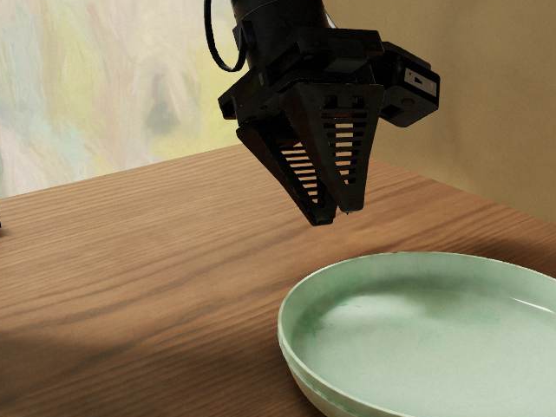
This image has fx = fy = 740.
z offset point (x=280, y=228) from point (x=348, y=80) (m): 0.141
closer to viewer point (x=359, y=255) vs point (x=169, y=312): point (x=169, y=312)
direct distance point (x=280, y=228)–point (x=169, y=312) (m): 0.144
